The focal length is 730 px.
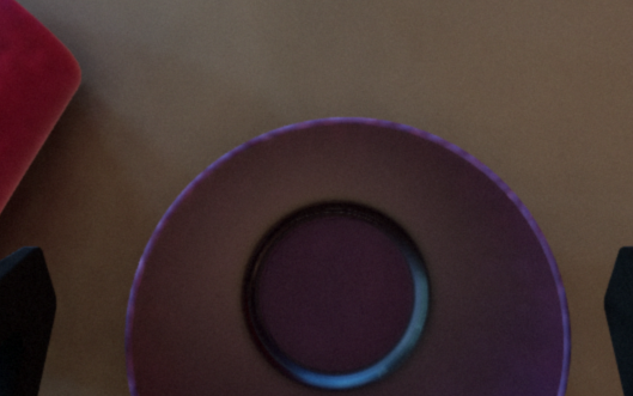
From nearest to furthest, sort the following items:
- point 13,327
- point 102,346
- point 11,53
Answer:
point 13,327 < point 11,53 < point 102,346

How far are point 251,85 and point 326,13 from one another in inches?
1.21

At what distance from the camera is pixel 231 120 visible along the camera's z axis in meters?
0.21

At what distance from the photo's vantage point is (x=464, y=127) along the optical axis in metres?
0.21

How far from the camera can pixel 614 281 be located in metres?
0.13

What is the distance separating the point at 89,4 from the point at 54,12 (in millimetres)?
11

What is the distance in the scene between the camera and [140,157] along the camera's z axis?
0.702 ft

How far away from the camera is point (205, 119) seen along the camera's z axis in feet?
0.70

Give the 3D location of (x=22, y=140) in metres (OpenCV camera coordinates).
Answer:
(-0.071, -0.014, 0.177)

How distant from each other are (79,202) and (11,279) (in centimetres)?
10.3

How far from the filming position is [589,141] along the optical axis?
21.4cm

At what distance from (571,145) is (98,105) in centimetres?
14.0

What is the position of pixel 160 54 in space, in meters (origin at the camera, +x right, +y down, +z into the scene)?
(-0.046, -0.043, 0.215)

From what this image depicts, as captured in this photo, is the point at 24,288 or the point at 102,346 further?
the point at 102,346

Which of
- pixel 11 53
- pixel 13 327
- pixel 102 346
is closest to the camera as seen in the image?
pixel 13 327

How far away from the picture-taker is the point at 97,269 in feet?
0.70

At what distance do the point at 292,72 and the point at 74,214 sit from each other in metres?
0.08

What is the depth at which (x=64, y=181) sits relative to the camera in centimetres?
21.4

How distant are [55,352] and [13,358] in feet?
0.33

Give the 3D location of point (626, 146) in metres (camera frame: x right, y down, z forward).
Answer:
(0.092, -0.015, 0.214)

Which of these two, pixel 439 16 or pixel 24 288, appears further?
pixel 439 16

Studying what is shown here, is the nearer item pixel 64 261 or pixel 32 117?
pixel 32 117

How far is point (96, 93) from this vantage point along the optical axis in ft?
0.70
